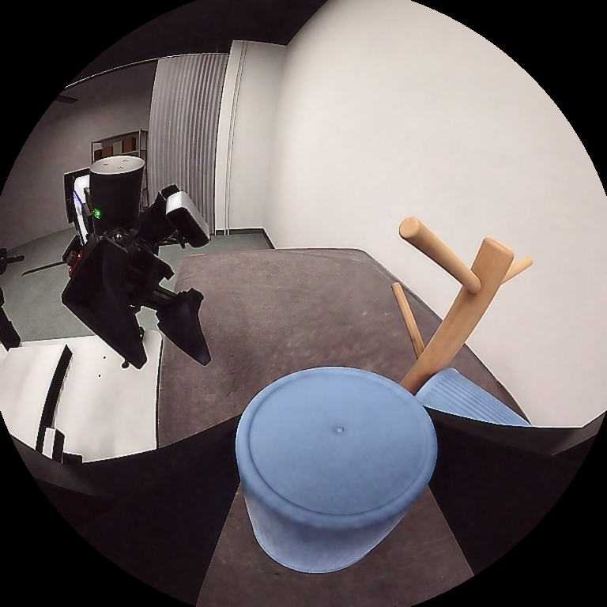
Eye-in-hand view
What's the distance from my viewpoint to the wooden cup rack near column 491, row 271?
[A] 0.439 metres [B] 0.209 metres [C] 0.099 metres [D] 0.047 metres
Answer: C
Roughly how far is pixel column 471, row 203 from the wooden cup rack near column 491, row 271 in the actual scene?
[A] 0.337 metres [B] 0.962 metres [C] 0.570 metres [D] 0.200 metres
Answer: C
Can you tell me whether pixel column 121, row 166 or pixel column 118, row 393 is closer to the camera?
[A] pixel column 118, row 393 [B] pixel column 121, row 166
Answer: B
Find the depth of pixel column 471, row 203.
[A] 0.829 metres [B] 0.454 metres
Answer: B
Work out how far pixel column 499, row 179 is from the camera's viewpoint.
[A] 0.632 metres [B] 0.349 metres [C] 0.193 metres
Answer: B
